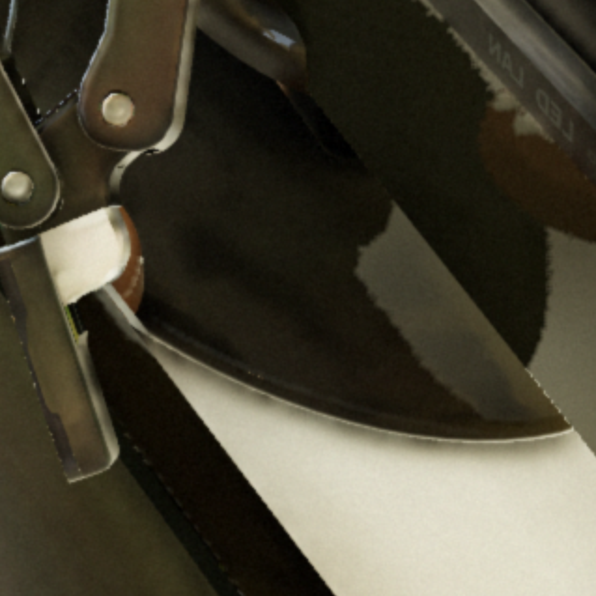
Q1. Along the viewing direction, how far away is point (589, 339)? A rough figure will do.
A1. 0.59 metres.

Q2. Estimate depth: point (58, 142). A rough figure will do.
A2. 0.37 metres.

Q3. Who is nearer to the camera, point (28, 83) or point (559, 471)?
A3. Point (559, 471).

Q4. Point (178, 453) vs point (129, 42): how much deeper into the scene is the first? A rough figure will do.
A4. 0.16 metres.

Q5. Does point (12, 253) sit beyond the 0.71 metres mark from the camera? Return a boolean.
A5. False

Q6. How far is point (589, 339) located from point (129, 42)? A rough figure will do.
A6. 0.25 metres.

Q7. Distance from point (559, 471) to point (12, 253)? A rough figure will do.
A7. 0.32 metres.

